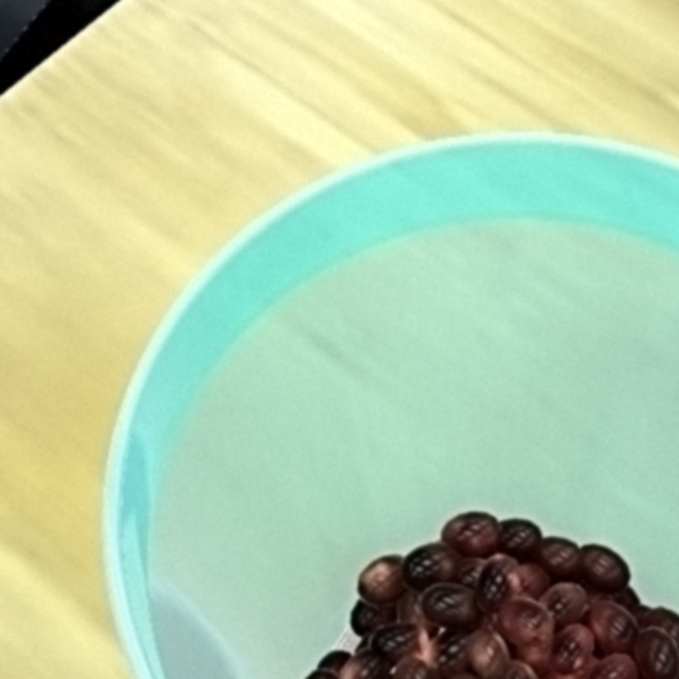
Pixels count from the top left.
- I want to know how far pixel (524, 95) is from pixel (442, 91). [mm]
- 14 millimeters.
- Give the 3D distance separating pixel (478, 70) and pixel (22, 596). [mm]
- 113 millimeters.
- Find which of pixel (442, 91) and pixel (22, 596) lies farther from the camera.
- Pixel (442, 91).
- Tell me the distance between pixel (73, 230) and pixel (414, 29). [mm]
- 68 millimeters.
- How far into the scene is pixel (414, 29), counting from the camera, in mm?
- 266 millimeters.
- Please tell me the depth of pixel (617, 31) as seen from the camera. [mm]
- 263 millimeters.
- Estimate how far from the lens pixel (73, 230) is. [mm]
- 249 millimeters.
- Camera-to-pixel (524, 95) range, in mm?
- 257 millimeters.
